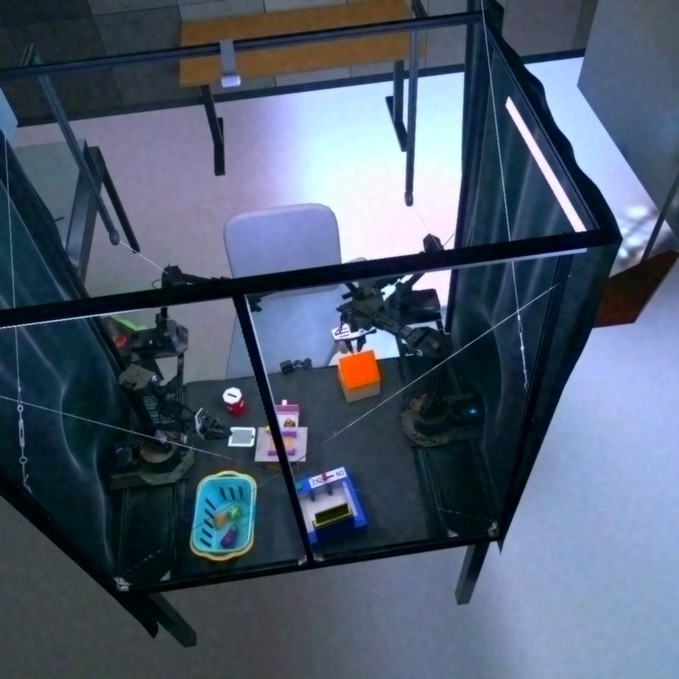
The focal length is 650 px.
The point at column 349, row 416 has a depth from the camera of 2.4 m.
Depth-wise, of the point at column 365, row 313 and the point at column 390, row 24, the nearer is the point at column 390, row 24.
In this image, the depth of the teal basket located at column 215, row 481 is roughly 2.1 m.
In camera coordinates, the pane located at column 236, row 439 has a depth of 2.2 m.
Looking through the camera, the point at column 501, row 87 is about 1.5 m away.
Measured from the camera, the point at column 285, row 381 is 2.5 m away.
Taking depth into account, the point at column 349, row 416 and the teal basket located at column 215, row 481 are 0.5 m apart.
